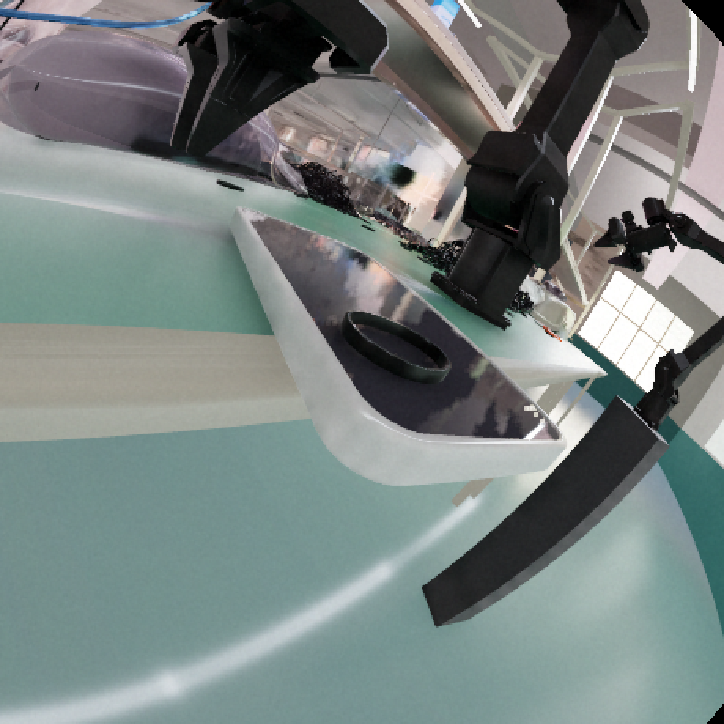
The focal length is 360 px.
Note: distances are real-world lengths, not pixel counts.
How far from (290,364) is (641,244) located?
97.0cm

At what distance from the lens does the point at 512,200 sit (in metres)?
0.235

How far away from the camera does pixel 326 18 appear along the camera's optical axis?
0.093m

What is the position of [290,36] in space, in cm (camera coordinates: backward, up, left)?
(-11.9, 15.8, 2.9)

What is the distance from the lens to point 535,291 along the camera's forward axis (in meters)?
1.182

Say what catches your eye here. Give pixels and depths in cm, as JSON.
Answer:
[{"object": "loose rubber ring", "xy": [351, 332], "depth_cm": 6.9}]

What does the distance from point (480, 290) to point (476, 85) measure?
0.621 meters

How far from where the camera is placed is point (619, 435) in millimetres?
594

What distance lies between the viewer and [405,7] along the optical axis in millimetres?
374

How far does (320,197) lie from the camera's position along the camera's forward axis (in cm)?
73.4

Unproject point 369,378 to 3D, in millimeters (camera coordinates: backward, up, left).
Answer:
(-63, -3, -1)

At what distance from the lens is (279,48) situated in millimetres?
120

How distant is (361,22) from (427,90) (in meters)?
0.892

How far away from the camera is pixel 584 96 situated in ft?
0.688

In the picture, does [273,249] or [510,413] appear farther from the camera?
[273,249]

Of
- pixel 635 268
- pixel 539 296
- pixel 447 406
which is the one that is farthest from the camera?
pixel 539 296

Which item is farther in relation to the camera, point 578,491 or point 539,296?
point 539,296

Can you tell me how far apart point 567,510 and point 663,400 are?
313 millimetres
